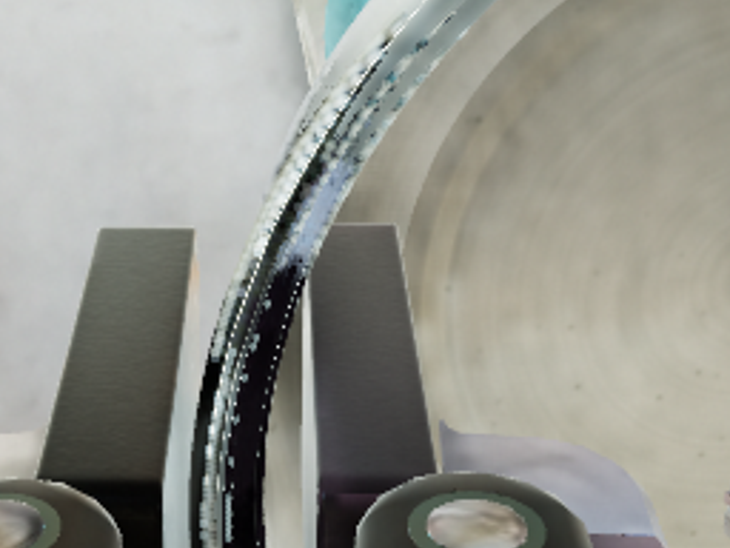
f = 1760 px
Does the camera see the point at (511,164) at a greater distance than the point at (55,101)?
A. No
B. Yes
A. No
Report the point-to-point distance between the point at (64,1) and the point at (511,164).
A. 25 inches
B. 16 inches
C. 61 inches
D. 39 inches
A. 25 inches
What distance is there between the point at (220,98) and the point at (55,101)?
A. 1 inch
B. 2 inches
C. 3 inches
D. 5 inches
C. 3 inches
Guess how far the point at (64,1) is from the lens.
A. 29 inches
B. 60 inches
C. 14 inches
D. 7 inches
A. 29 inches
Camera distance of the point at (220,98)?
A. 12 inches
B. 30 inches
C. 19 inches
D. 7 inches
B. 30 inches
